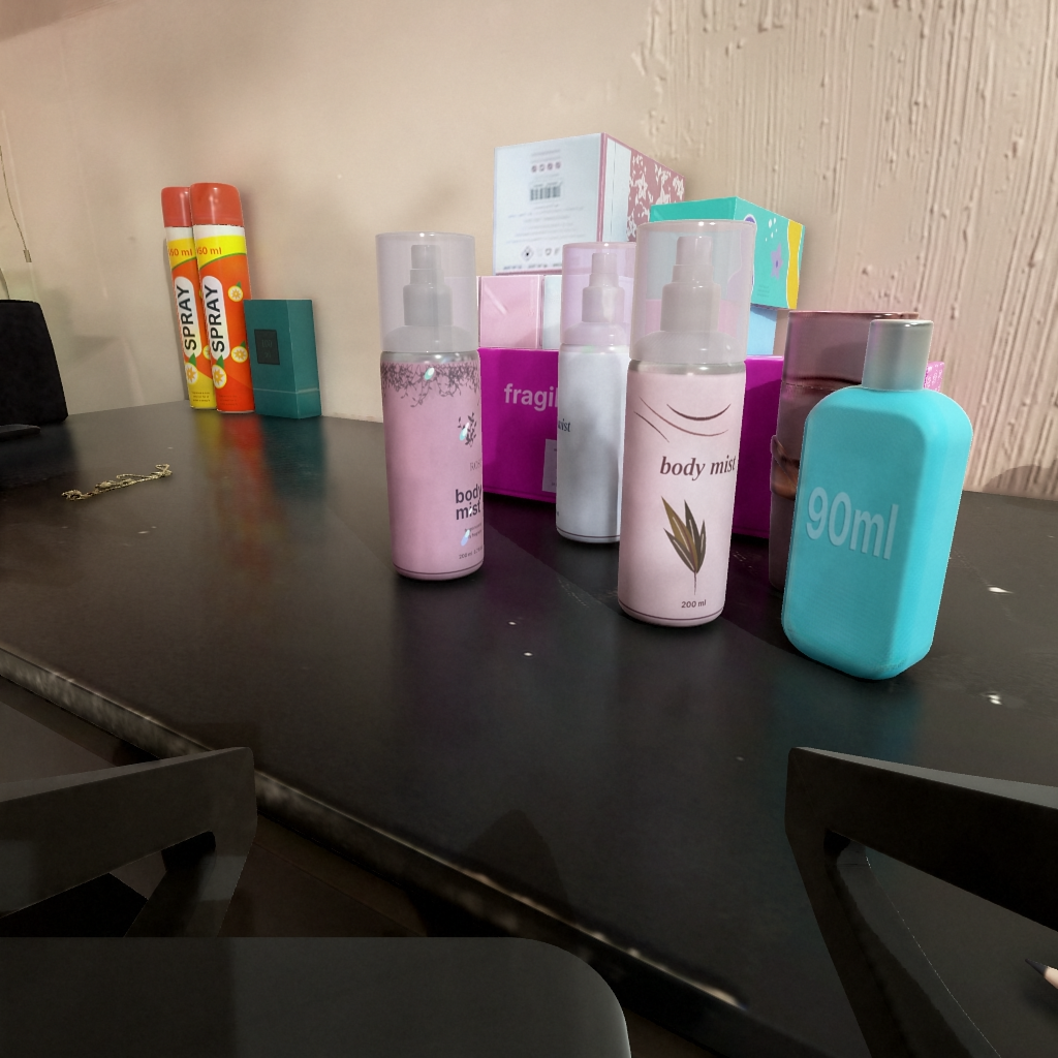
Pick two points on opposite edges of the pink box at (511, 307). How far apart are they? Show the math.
True size ≈ 5.0 cm
Edges: (511, 348), (512, 276)
Size in the image = √((512 - 511)² + (348 - 276)²) = 72 px
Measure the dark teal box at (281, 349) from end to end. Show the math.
True size ≈ 14.2 cm
Edges: (277, 299), (288, 417)
Size in the image = √((288 - 277)² + (417 - 299)²) = 119 px
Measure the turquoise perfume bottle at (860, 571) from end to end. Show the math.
True size ≈ 11.2 cm
Edges: (841, 670), (896, 390)
Size in the image = √((896 - 841)² + (670 - 390)²) = 285 px
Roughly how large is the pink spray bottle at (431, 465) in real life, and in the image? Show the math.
True size ≈ 11.9 cm
Edges: (430, 352), (434, 580)
Size in the image = √((434 - 430)² + (580 - 352)²) = 228 px
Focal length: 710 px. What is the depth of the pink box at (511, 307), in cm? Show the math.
Depth = focal length · true size / size in the image = 710 · 5.0 / 72 = 49.3 cm
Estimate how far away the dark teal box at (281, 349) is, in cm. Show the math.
Depth = focal length · true size / size in the image = 710 · 14.2 / 119 = 84.7 cm
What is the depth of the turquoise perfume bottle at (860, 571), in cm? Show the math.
Depth = focal length · true size / size in the image = 710 · 11.2 / 285 = 27.9 cm
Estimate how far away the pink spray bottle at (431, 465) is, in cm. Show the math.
Depth = focal length · true size / size in the image = 710 · 11.9 / 228 = 37.1 cm
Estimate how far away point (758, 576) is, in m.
0.397
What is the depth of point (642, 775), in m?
0.231
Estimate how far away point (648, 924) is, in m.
0.176
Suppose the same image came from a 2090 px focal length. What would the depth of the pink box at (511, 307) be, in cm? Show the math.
Depth = focal length · true size / size in the image = 2090 · 5.0 / 72 = 145.1 cm
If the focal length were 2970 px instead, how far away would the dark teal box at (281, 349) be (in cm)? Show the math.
Depth = focal length · true size / size in the image = 2970 · 14.2 / 119 = 354.4 cm
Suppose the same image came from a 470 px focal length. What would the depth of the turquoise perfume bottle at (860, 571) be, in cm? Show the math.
Depth = focal length · true size / size in the image = 470 · 11.2 / 285 = 18.5 cm
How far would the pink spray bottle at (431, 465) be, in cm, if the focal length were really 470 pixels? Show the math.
Depth = focal length · true size / size in the image = 470 · 11.9 / 228 = 24.5 cm
